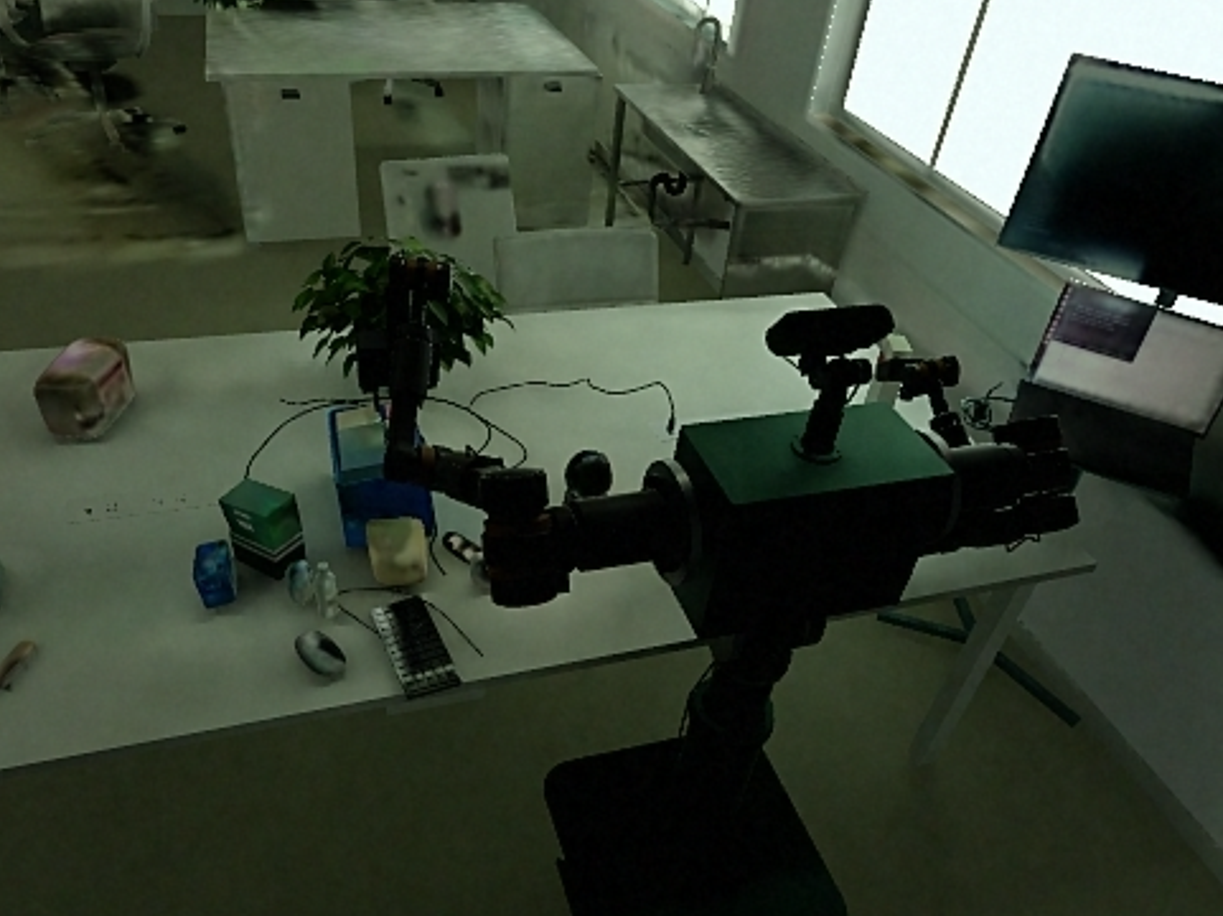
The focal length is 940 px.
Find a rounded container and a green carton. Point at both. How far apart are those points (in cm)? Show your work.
Rounded container: at (75, 408), depth: about 187.6 cm
Green carton: at (252, 520), depth: about 160.3 cm
Difference across the image: about 49.9 cm
Depth difference = 187.6 - 160.3 = 27.3 cm
Straight-line distance = sqrt(difference across the image^2 + depth difference^2) = sqrt(49.9^2 + 27.3^2) = 56.9 cm
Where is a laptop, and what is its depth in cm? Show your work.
Location: (1153, 393)
Opposite edges: (1101, 472), (1157, 305)
Span in the image = sqrt((1157 - 1101)^2 + (472 - 305)^2) = 176 px
Actual span: about 36.0 cm
Depth = focal length * actual span / span in the image = 940 * 36.0 / 176 = 192.3 cm
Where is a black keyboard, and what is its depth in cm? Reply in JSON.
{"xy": [428, 650], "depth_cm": 156.9}
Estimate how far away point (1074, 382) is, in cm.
206.6
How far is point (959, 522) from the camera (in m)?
1.36
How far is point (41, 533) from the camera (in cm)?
173.1
